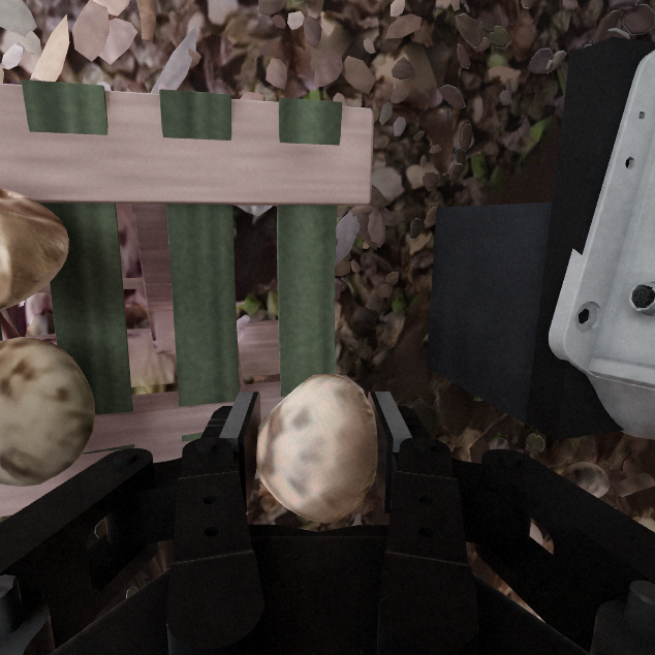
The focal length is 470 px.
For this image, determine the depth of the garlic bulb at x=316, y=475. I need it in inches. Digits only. 5.0
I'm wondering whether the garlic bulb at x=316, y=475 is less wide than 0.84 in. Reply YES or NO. NO
